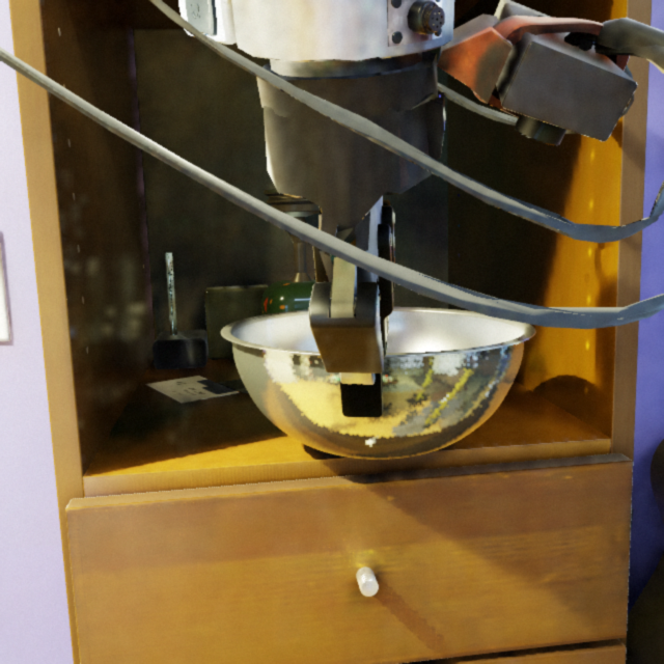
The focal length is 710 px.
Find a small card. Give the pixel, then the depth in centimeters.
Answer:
(178, 389), 63.0 centimeters

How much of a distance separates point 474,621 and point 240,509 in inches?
6.68

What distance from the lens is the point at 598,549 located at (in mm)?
461

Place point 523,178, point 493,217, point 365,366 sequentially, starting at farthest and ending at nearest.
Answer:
point 493,217, point 523,178, point 365,366

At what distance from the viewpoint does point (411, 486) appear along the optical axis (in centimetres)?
43.8

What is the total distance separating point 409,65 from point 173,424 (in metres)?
0.338

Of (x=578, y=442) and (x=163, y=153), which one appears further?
(x=578, y=442)

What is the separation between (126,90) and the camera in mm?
676

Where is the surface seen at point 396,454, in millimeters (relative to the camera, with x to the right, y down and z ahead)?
(37, 71, 413)

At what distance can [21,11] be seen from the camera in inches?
15.08

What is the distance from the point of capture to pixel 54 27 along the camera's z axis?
1.353 ft

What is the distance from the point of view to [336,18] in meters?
0.247

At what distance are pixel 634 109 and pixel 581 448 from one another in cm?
21.5

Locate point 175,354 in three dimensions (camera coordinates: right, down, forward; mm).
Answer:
(-156, 22, 713)

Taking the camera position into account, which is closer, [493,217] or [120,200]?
[120,200]

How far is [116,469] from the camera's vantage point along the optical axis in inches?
17.25

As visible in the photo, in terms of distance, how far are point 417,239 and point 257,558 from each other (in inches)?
18.47

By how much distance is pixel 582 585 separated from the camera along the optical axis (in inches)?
18.27

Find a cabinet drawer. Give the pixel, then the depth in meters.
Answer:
(412, 564), 0.446 meters
